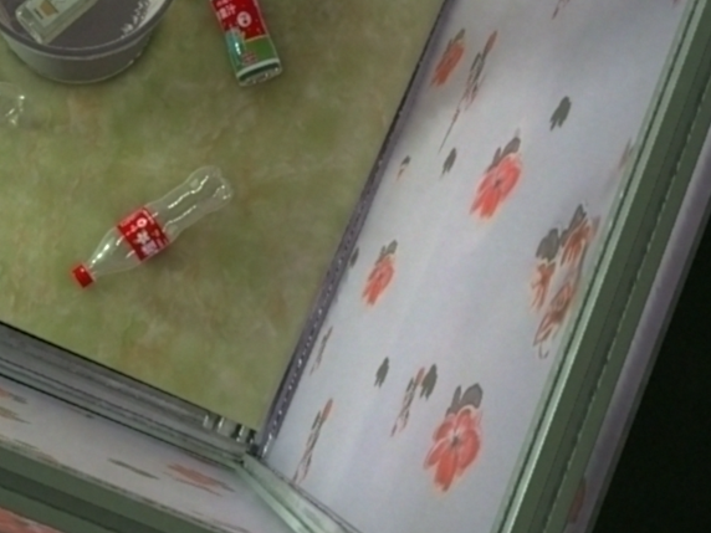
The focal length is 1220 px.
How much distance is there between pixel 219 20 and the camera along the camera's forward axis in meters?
1.652

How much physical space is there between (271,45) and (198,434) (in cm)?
54.7

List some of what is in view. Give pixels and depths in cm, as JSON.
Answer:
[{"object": "clear plastic bottle", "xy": [152, 227], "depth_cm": 158.8}]

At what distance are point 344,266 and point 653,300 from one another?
98.7 cm

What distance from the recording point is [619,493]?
2.595 metres

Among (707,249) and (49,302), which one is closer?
(49,302)

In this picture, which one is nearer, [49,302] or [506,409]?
[506,409]

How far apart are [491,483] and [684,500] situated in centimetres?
188.5

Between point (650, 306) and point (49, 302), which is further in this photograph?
point (49, 302)

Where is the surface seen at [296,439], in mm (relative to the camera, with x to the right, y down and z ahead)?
(-75, 218, 1552)

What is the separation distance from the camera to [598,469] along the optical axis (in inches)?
28.17

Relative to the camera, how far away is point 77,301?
1.621m

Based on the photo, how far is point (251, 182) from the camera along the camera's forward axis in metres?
1.679

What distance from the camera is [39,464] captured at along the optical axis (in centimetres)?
63.9

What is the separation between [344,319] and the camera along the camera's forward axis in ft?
5.167

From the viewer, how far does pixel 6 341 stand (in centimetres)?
165.8

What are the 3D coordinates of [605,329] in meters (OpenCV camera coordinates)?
(0.144, 0.036, 0.718)

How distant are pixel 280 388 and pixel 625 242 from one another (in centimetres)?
101.7
